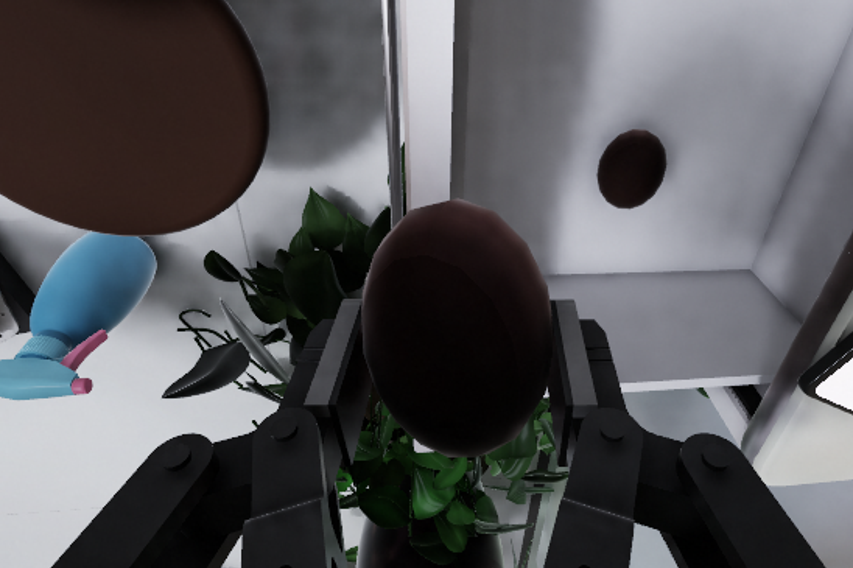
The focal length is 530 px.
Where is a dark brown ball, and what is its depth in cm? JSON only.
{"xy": [427, 364], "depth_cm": 11.5}
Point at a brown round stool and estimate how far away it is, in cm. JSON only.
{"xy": [72, 49], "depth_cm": 33.1}
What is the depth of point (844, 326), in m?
0.264
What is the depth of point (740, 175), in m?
0.424
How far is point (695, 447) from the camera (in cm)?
10.0
